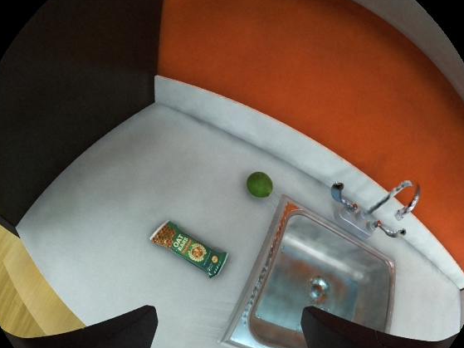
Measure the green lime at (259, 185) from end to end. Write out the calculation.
True size ≈ 5.6 cm
Edges: (259, 171), (259, 197)
Apparent size = 197 − 171 = 26 px
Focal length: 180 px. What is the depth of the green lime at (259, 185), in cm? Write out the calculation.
Distance from the camera = focal length × true size / apparent size = 180 × 5.6 / 26 = 38.8 cm
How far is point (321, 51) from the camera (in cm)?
27.8
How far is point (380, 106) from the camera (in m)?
0.29
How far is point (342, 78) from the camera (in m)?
0.30
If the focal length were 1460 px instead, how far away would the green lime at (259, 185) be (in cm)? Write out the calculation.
Distance from the camera = focal length × true size / apparent size = 1460 × 5.6 / 26 = 314.5 cm
